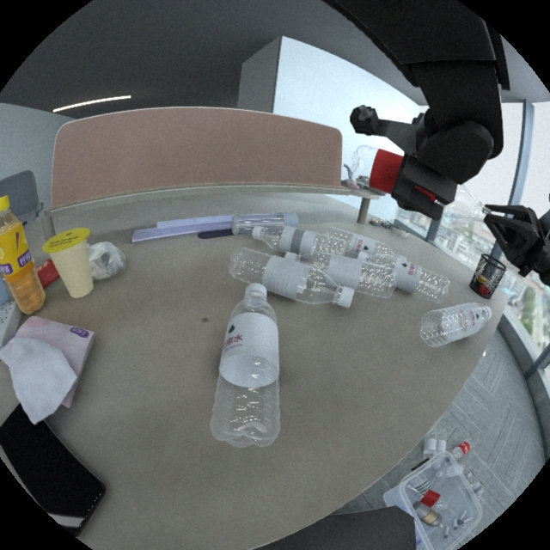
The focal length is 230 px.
d(the lilac strips @ (169, 230), the clear water bottle @ (244, 349)): 45.4 centimeters
the clear water bottle @ (244, 349) camera range: 19.7 centimeters
depth reading for the lilac strips @ (169, 230): 53.5 centimeters
camera range to the pink tissue pack @ (39, 370): 12.9 centimeters
pixel (339, 204) depth beyond pixel (378, 307): 70.1 centimeters
viewer distance to pixel (198, 210): 75.0 centimeters
pixel (395, 302) distance to camera: 38.4 centimeters
